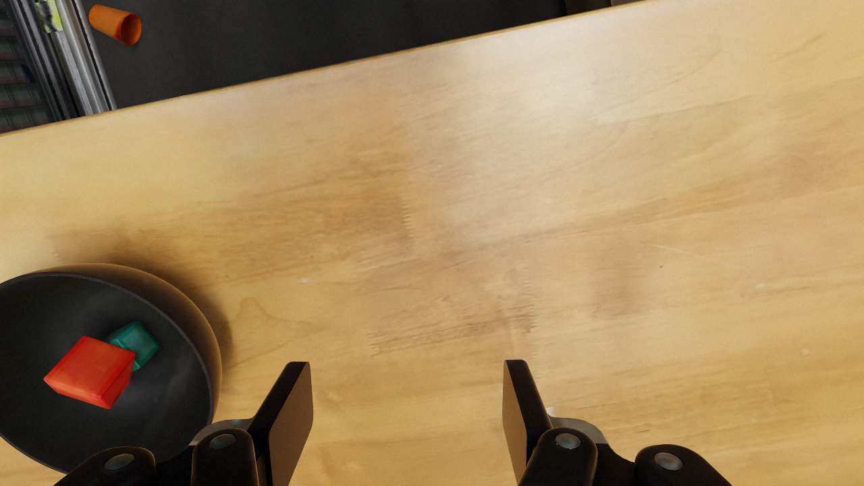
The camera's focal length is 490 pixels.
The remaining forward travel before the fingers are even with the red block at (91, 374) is 17 centimeters.
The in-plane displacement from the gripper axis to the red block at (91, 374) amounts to 23 centimeters left and 9 centimeters down.
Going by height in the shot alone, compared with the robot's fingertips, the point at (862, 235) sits higher.
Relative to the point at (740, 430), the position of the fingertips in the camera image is higher.
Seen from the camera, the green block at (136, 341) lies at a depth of 37 centimeters.
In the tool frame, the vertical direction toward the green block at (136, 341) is down.
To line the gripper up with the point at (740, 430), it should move 27 centimeters right and 18 centimeters down.
